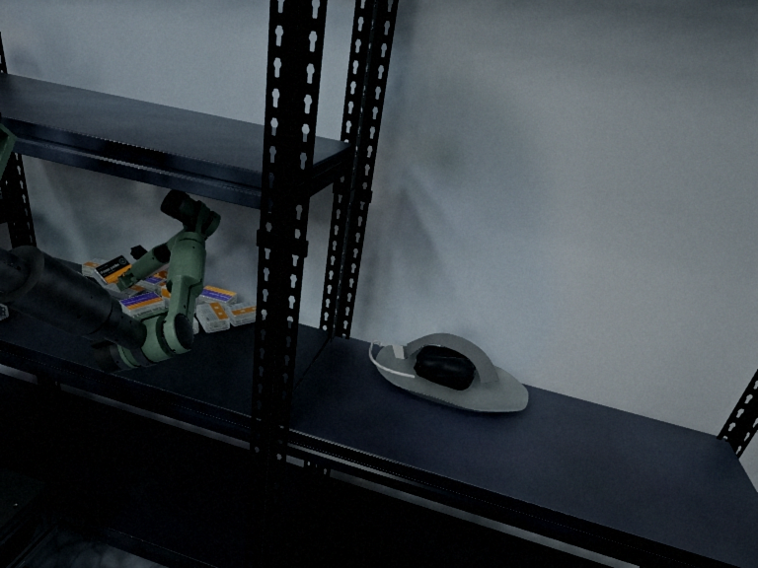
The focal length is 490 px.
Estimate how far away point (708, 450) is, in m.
1.025
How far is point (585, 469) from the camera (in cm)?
92.0
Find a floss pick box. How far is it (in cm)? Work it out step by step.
Location: (213, 319)
Edges: (198, 319), (227, 314)
Span in pixels = sqrt((227 - 198)^2 + (319 - 314)^2) = 29 px
Actual span ≈ 6.9 cm
Depth = focal length * actual span / span in pixels = 490 * 6.9 / 29 = 116.6 cm
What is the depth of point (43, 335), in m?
1.035
